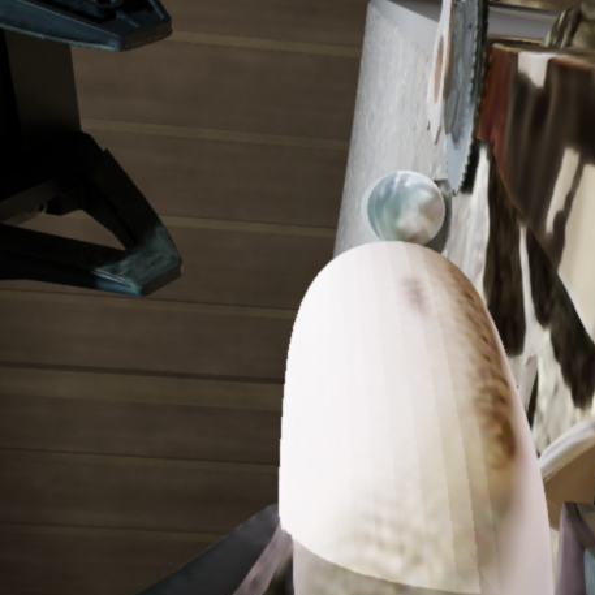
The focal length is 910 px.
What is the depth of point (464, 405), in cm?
8.0
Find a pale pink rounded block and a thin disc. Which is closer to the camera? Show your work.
Pale pink rounded block: pixel (426, 415), depth ≈ 7.8 cm
Thin disc: pixel (435, 110), depth ≈ 63.6 cm
Depths: 7.8 < 63.6
Closer: pale pink rounded block
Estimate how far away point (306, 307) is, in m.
0.10
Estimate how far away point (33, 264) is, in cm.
22.8
